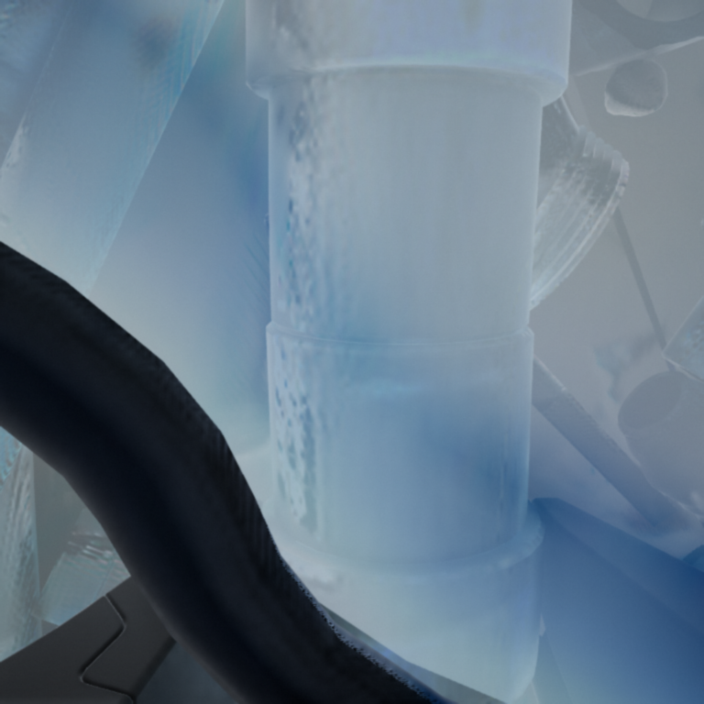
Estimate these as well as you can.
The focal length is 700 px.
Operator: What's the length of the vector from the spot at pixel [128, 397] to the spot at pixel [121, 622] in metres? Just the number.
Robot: 0.054
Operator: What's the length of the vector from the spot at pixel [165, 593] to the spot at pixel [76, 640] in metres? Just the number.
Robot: 0.047
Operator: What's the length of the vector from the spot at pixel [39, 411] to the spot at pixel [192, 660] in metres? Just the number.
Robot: 0.054
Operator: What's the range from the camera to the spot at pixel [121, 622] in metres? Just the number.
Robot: 0.066
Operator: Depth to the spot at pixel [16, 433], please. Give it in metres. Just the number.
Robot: 0.025
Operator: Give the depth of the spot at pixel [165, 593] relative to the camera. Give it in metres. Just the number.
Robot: 0.024
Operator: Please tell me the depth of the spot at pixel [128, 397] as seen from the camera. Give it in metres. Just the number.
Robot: 0.020
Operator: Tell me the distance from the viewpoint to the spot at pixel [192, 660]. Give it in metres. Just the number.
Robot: 0.068
